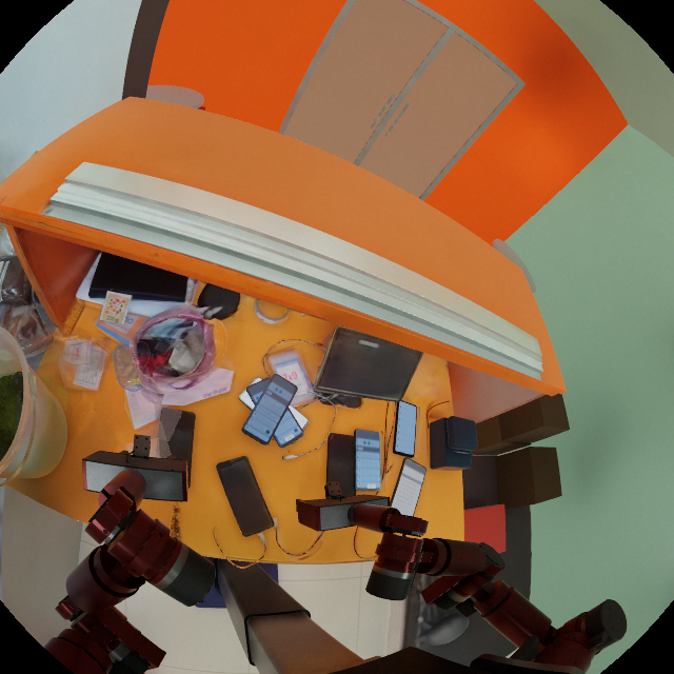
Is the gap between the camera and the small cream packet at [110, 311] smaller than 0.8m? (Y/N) Y
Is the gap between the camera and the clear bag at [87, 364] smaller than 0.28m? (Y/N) N
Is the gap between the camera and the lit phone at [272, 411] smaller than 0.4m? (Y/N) N
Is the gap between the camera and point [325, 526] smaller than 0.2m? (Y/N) N
